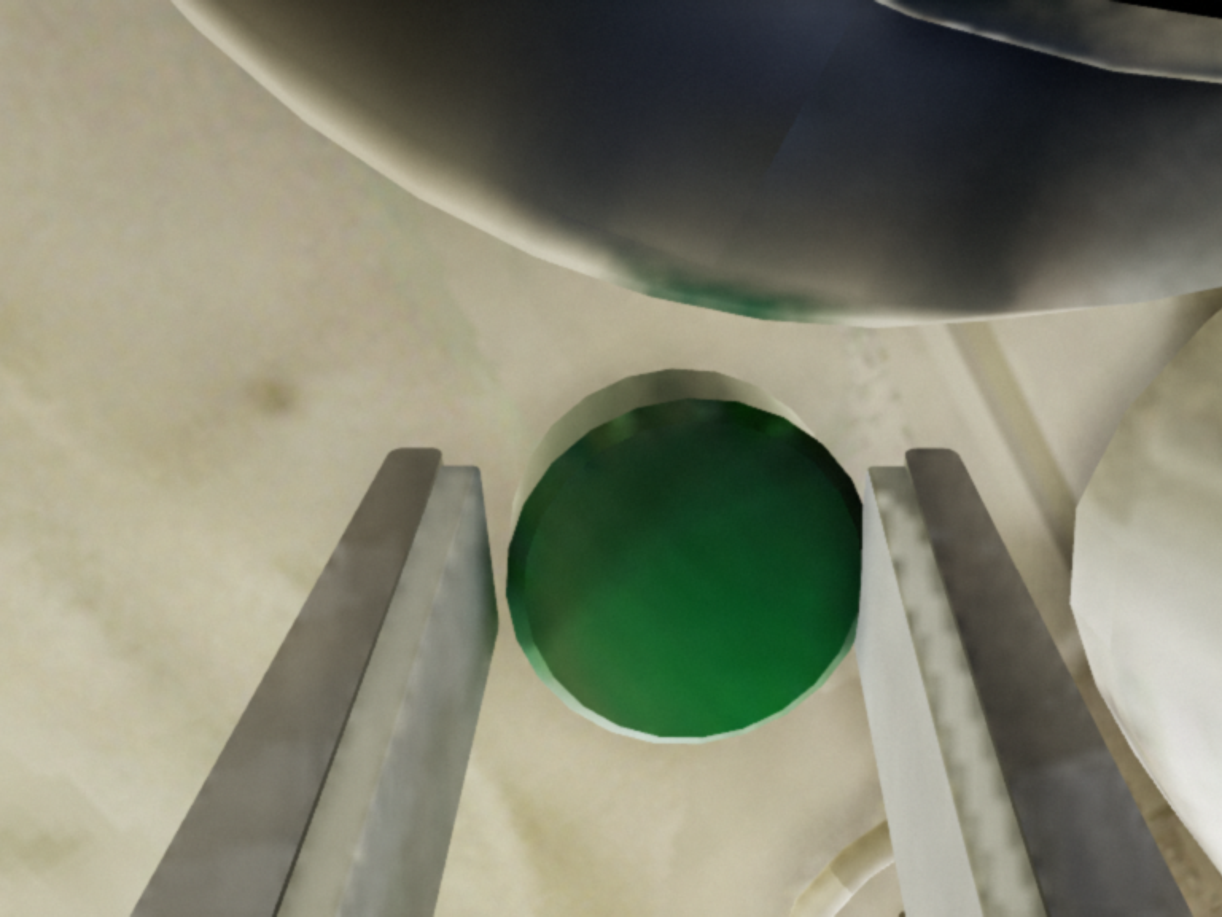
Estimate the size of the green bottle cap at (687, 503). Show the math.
True size ≈ 3.2 cm
Edges: (674, 743), (695, 371)
Size in the image = √((695 - 674)² + (743 - 371)²) = 373 px
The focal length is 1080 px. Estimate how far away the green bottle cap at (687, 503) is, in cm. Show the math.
Depth = focal length · true size / size in the image = 1080 · 3.2 / 373 = 9.3 cm
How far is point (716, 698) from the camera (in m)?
0.09
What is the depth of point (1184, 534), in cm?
11.5
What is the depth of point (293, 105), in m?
0.04
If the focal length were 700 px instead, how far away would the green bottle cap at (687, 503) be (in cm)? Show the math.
Depth = focal length · true size / size in the image = 700 · 3.2 / 373 = 6.0 cm
